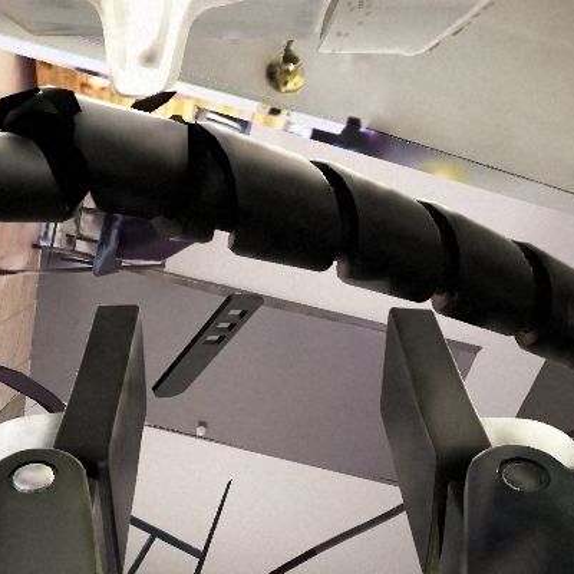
### What is the Euclidean distance from the gripper fingertips to the spot at (171, 33), in centimetres? Reply in plain English.
About 5.6 cm.

